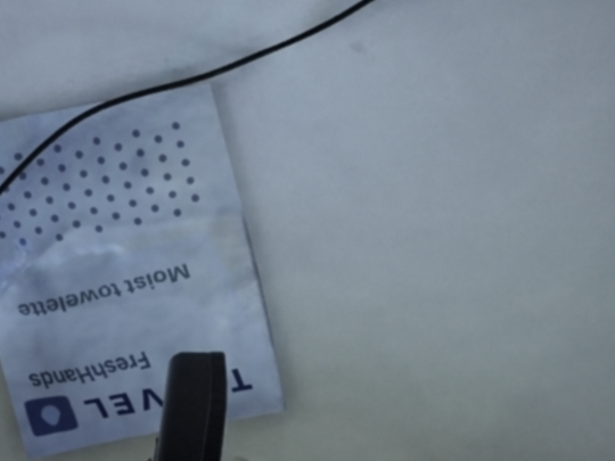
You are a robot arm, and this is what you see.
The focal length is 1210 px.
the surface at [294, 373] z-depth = 268 mm.
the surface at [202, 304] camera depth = 258 mm.
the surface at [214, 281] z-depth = 258 mm.
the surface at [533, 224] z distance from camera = 258 mm.
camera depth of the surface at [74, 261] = 254 mm.
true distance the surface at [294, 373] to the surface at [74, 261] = 54 mm.
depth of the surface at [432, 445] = 274 mm.
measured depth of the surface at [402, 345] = 266 mm.
